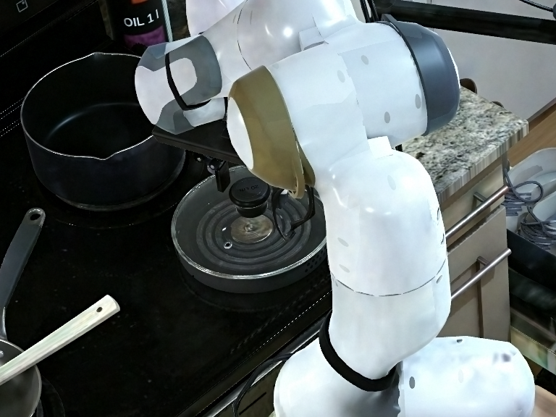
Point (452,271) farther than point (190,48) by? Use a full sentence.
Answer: Point (452,271) is farther from the camera than point (190,48) by 0.77 meters.
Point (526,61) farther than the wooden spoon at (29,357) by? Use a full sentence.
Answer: Point (526,61) is farther from the camera than the wooden spoon at (29,357) by 1.54 meters.
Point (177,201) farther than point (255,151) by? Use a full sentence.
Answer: Point (177,201) is farther from the camera than point (255,151) by 0.79 meters.
